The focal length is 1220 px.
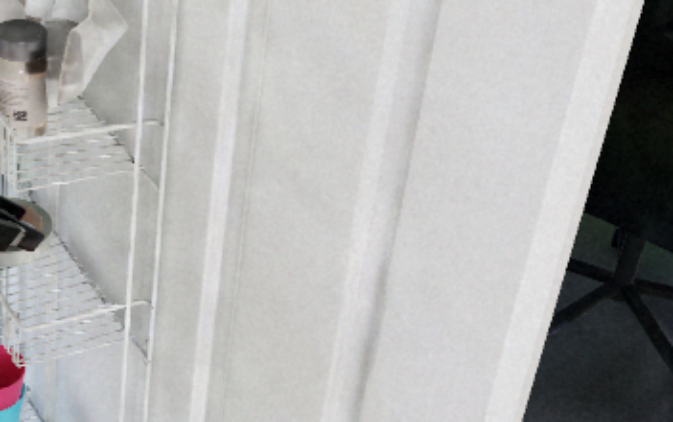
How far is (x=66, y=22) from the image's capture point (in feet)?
3.467

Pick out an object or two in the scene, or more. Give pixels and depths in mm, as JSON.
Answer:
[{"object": "desk chair", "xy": [635, 181], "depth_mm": 2678}]

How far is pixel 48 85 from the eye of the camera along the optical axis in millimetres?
1051

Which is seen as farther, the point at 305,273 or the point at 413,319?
the point at 305,273

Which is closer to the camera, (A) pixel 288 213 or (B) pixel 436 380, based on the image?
(B) pixel 436 380

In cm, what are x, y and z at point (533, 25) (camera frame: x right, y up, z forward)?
(10.4, 9.7, 63.1)

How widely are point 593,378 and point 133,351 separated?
184.7cm

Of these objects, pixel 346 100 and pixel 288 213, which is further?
pixel 288 213

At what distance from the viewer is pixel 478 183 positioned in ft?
2.303

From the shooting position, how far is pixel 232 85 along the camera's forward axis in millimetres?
926

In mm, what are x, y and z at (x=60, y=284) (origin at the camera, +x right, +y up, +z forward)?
(-306, -81, 1372)

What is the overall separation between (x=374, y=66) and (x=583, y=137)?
0.168 m

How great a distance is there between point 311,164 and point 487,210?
190mm

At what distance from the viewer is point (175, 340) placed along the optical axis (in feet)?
3.671

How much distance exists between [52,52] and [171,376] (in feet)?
1.044

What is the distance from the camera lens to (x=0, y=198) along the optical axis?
121.1 cm

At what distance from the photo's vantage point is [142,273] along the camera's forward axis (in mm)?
1169

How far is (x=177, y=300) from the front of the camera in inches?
43.09
